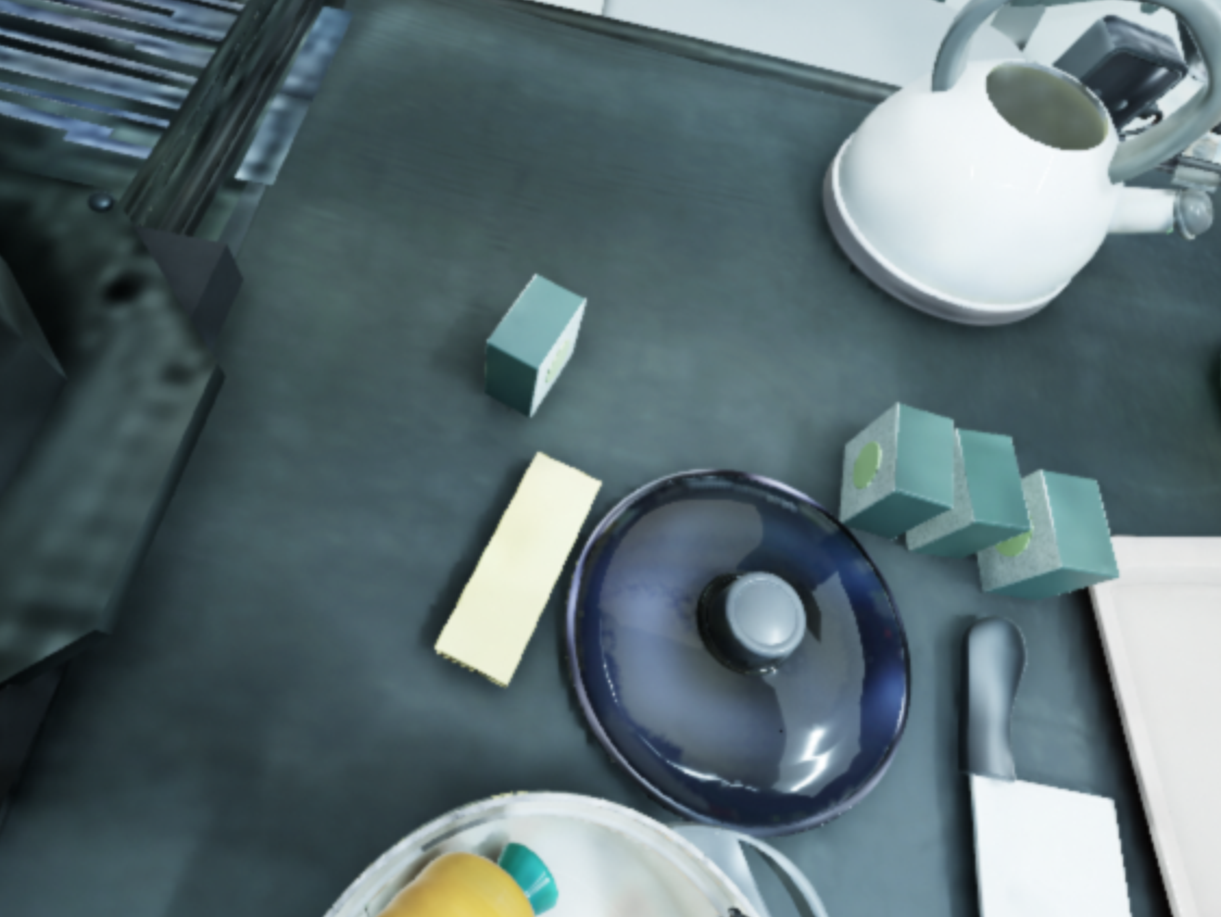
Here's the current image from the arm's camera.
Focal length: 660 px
Question: Need the yellow block at (511, 561)'s length.
[a] 3.7 cm [b] 1.8 cm [c] 7.6 cm [d] 0.9 cm
Answer: [c]

Question: Find the depth of the white toy cleaver at (1078, 896).
[a] 42.7 cm [b] 20.3 cm
Answer: [b]

Question: Hey, how wide's the yellow block at (511, 561)?
[a] 2.6 cm [b] 0.6 cm [c] 1.2 cm [d] 5.5 cm
Answer: [a]

